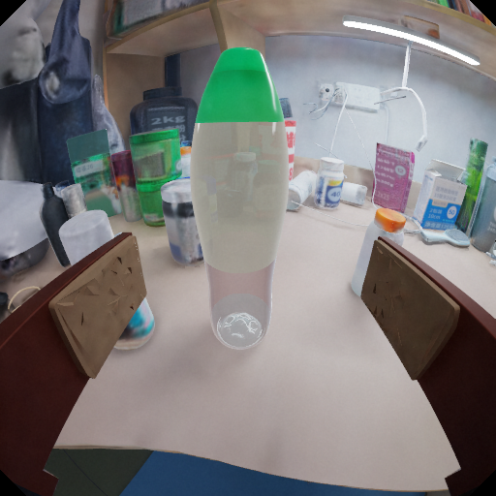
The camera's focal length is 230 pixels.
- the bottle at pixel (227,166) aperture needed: 6 cm
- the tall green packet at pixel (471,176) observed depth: 34 cm
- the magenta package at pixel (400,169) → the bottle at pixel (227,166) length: 49 cm
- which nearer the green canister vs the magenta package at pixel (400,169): the green canister
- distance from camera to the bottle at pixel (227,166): 11 cm
